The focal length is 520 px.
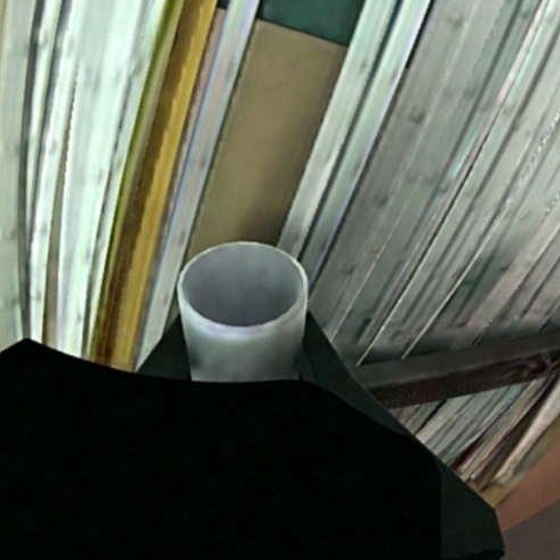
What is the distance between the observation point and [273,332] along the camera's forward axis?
0.328 ft

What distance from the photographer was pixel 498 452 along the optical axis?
22.9cm

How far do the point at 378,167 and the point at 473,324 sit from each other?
75 millimetres

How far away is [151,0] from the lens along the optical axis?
0.292 ft

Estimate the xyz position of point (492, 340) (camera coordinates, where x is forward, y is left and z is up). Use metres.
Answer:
(0.174, -0.074, -0.023)

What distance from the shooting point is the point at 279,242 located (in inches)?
5.59

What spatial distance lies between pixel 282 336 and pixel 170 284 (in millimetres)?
60

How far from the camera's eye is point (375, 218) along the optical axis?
0.451 ft

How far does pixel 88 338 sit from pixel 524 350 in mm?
142

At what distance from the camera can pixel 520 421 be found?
216 millimetres

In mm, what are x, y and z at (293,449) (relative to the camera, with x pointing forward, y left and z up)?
(19, -1, -6)

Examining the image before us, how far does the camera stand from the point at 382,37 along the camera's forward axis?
0.10 metres

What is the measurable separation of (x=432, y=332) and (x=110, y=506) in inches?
6.36

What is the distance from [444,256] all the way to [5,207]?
4.71 inches

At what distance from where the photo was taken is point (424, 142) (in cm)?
12.3

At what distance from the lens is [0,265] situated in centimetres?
12.6

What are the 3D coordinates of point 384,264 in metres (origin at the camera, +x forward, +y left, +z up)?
(0.149, -0.030, 0.004)

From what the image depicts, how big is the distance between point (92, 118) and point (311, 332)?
6.8 centimetres
